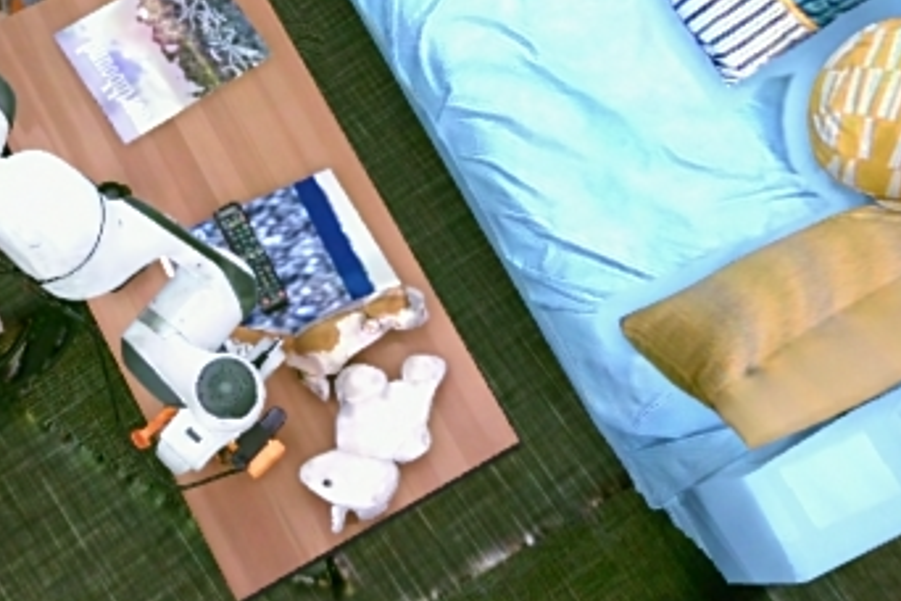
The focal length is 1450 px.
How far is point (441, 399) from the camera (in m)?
2.018
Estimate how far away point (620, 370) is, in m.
2.077
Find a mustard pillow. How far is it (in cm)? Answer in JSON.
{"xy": [868, 312], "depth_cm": 188.1}
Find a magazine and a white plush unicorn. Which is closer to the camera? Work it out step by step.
Magazine: pixel (127, 40), depth ≈ 215.2 cm
White plush unicorn: pixel (370, 441), depth ≈ 193.4 cm
Comparison: 193.4 < 215.2
Answer: white plush unicorn
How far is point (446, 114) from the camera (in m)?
2.196
